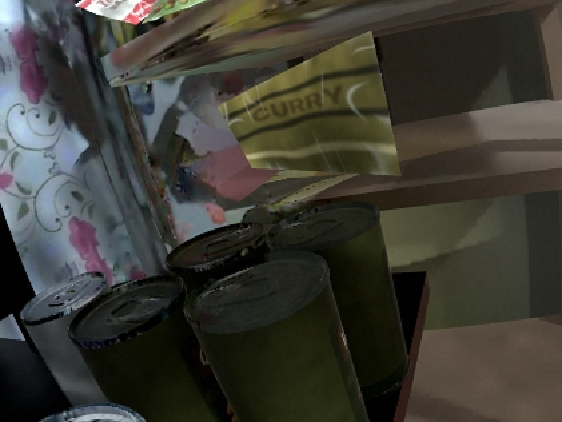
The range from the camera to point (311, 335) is 5.1 inches.
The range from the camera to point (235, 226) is 9.0 inches.
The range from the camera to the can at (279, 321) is 4.8 inches.
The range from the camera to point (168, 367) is 5.7 inches.
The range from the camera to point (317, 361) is 5.2 inches.
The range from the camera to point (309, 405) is 5.2 inches.
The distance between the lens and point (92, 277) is 8.7 inches.
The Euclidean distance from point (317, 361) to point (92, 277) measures 5.8 inches.
